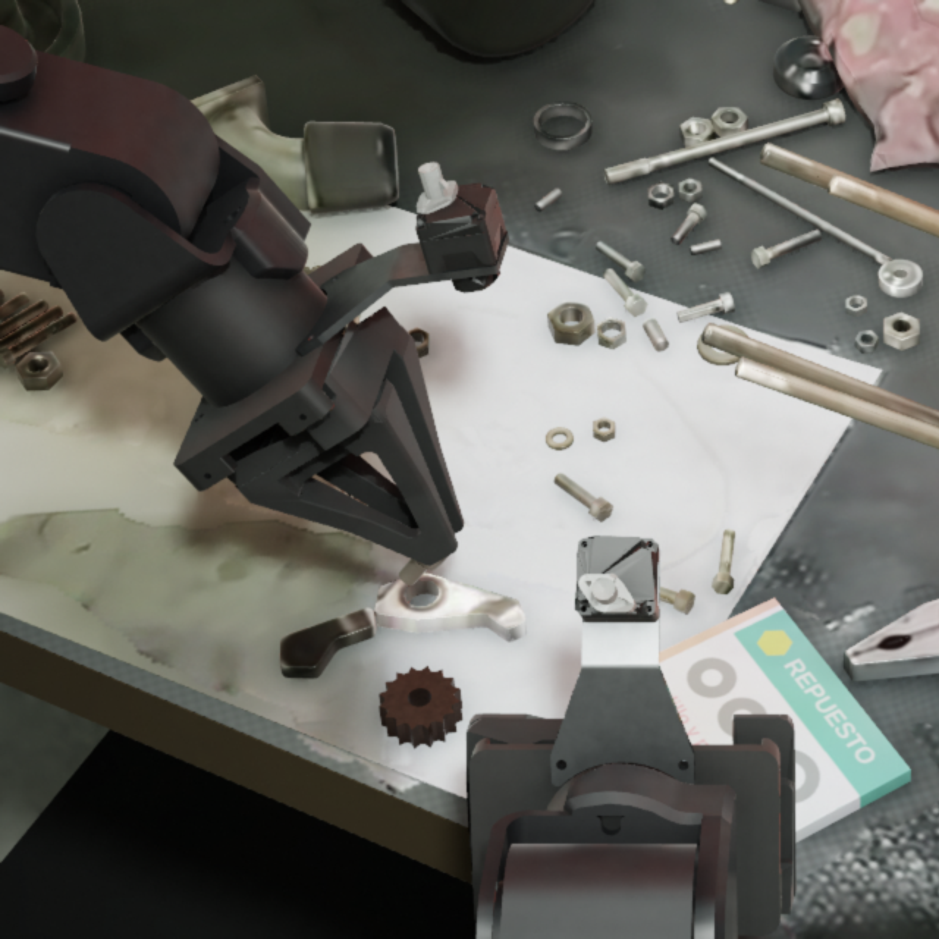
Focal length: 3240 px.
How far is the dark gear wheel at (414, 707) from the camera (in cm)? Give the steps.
Actual size ≈ 3.2 cm
Opposite edges: (378, 707), (462, 707)
Apparent size = 462 − 378 = 84 px
Distance = focal length × actual size ÷ apparent size = 3240 × 3.2 ÷ 84 = 123.4 cm
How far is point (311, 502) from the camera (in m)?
1.177
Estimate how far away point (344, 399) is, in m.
1.129
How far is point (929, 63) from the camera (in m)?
1.466
